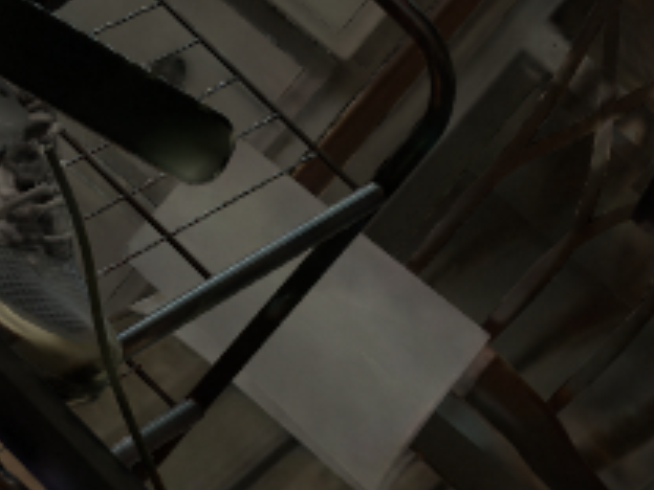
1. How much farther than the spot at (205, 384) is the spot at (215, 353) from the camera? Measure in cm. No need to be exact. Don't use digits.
One hundred seven centimetres
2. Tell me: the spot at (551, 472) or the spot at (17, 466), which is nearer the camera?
The spot at (17, 466)
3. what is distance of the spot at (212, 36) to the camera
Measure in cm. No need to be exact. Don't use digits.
Three hundred ninety-five centimetres
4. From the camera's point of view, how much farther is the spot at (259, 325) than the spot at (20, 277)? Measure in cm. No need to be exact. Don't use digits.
Forty-five centimetres
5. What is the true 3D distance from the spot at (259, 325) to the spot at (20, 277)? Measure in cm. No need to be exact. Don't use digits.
Forty-six centimetres
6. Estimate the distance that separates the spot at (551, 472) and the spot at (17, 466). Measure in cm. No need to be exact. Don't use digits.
One hundred eight centimetres
